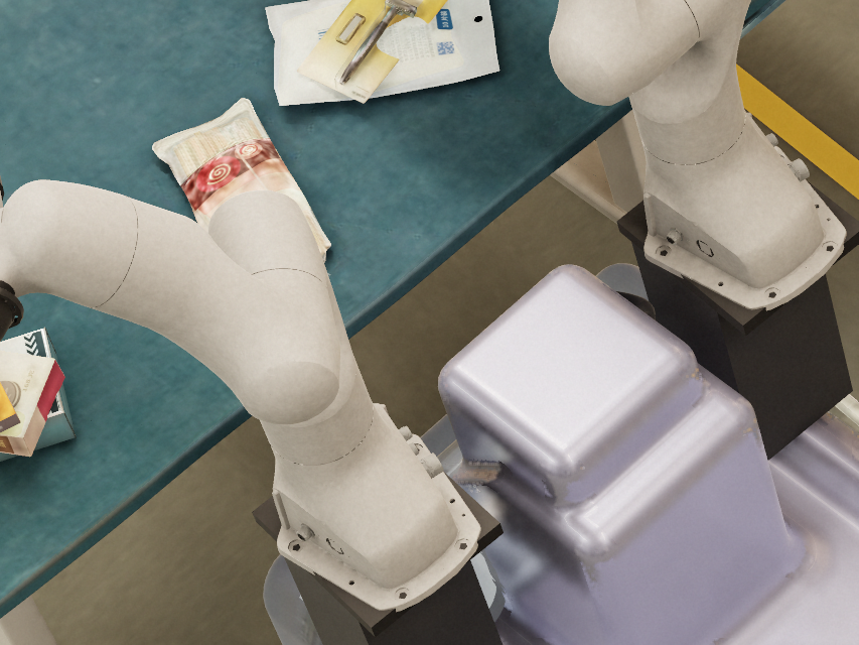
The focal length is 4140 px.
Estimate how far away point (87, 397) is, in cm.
441.7
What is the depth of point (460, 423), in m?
4.313
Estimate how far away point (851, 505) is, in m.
4.531
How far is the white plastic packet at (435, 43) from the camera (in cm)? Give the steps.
Physical size ≈ 12.1 cm
Endpoints: (386, 53), (494, 33)
Apparent size = √((494 - 386)² + (53 - 33)²) = 110 px
Depth = focal length · physical size / apparent size = 4140 · 12.1 / 110 = 455.4 cm
